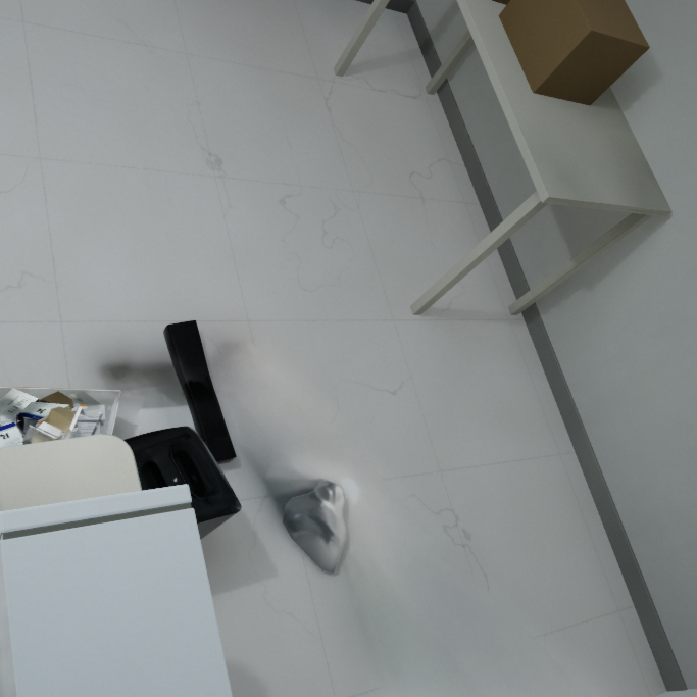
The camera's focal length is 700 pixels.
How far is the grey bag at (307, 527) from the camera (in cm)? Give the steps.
Actual span ≈ 18.6 cm
Opposite edges: (284, 527), (345, 527)
Span in the image = 345 − 284 = 61 px
Distance from the camera = focal length × actual span ÷ span in the image = 700 × 18.6 ÷ 61 = 213.4 cm
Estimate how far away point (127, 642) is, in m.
0.693
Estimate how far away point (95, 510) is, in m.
0.732
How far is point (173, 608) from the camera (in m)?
0.726
